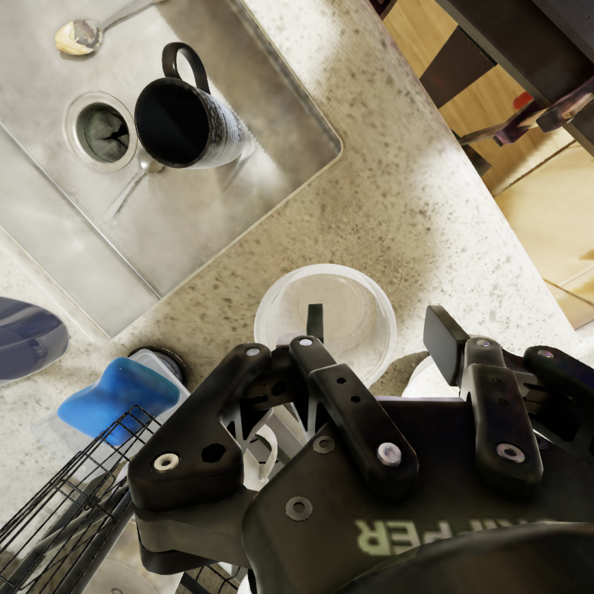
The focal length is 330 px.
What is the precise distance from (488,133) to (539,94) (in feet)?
0.384

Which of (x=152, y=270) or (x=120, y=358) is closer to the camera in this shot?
(x=120, y=358)

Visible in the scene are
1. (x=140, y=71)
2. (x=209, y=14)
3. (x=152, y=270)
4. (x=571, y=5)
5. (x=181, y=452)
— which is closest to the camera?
(x=181, y=452)

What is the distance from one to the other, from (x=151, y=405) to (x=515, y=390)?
0.354m

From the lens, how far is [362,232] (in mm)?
354

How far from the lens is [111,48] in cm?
46.4

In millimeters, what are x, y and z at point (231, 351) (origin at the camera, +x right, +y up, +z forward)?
(-22, -19, 118)

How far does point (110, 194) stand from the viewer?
0.540 metres

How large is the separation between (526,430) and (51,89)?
0.686m

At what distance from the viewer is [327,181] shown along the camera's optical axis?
341 millimetres

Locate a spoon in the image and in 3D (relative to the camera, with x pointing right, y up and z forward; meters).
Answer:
[91, 31], at (-0.288, 0.376, 0.458)

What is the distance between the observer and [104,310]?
1.595ft

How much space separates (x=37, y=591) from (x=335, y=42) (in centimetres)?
62.9

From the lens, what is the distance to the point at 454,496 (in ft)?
0.224

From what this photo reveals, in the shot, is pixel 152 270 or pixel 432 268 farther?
pixel 152 270

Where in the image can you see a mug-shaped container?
(201,127)

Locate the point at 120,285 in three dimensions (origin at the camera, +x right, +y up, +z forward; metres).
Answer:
(-0.275, 0.021, 0.534)

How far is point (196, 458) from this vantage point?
0.077m

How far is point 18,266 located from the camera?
0.426 m
